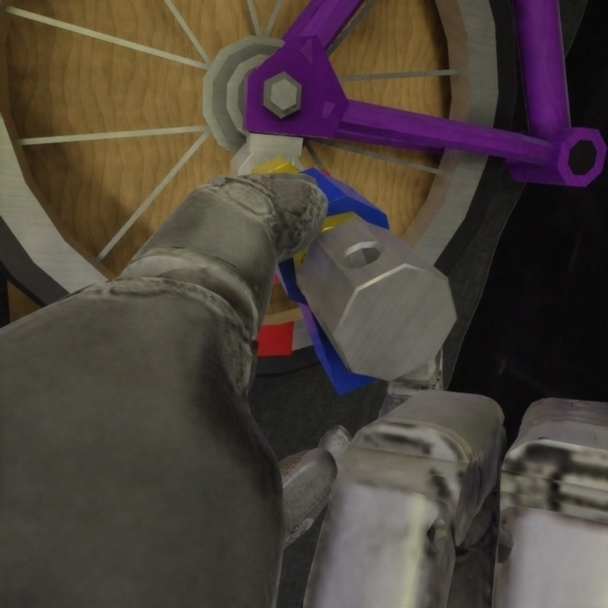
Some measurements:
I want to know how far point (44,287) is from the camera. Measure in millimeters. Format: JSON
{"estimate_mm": 234}
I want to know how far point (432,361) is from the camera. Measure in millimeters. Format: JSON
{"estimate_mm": 143}
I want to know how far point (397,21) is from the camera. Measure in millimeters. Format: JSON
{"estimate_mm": 290}
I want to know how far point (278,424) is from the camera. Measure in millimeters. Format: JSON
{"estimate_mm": 350}
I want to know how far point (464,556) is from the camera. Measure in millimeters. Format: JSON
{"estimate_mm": 83}
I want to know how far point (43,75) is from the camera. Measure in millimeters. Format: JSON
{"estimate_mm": 250}
